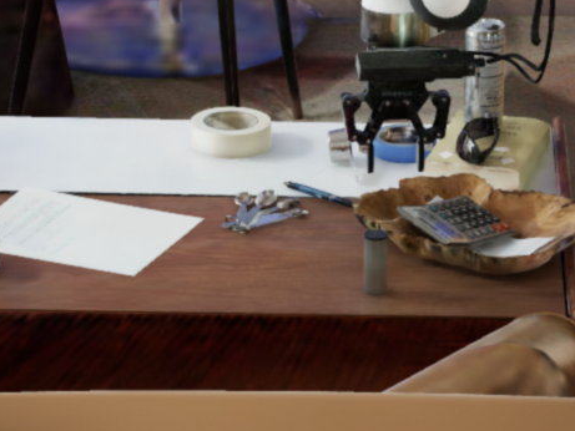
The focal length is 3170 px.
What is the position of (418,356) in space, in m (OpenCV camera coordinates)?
(0.168, 0.181, 4.063)

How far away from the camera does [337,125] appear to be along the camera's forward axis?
15.346 ft

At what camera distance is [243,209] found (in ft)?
14.280

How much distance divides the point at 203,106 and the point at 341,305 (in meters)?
1.875

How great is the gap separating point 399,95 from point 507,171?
404 millimetres

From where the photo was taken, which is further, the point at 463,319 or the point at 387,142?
the point at 387,142

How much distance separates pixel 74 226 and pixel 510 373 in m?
1.000

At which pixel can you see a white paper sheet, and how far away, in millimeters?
(79, 239), 4277 millimeters

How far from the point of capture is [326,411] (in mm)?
2820

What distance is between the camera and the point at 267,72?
19.926 feet

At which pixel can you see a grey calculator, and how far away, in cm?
(479, 229), 421.3 cm

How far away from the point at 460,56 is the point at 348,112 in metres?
0.177

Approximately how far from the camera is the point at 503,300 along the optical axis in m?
4.084

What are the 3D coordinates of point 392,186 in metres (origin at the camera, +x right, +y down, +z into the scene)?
(0.147, -0.041, 4.452)

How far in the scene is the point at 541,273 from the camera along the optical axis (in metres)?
4.166

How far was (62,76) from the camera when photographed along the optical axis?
226.74 inches

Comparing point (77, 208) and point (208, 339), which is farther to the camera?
point (77, 208)

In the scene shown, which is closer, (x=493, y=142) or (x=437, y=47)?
(x=437, y=47)

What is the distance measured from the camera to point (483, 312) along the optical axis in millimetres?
4051
